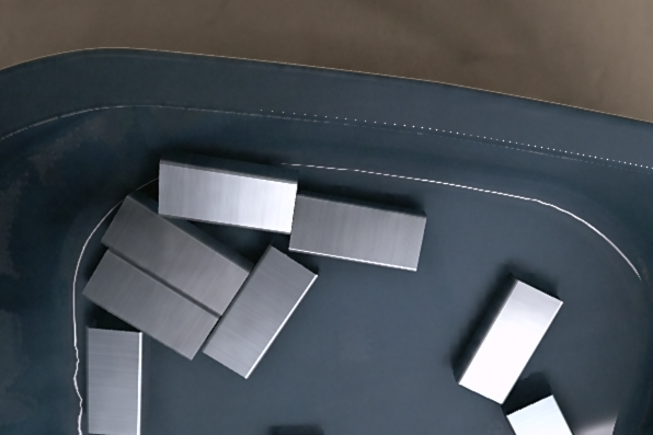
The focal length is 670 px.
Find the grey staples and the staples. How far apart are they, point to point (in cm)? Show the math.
Grey staples: pixel (202, 201), depth ≈ 14.0 cm
Staples: pixel (494, 346), depth ≈ 15.3 cm
Gap across the image ≈ 7.1 cm
Depth gap = 15.3 - 14.0 = 1.3 cm
Straight-line distance = √(gap across the image² + depth gap²) = √(7.1² + 1.3²) = 7.2 cm
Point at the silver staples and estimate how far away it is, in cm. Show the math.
Position in the image: (174, 250)
Edges: (116, 214), (238, 290)
Span in pixels = √((238 - 116)² + (290 - 214)²) = 144 px
Physical span ≈ 3.0 cm
Depth = focal length · physical span / span in pixels = 670 · 3.0 / 144 = 14.0 cm
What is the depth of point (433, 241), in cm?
15.3
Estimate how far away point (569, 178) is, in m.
0.141
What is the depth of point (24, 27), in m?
0.141
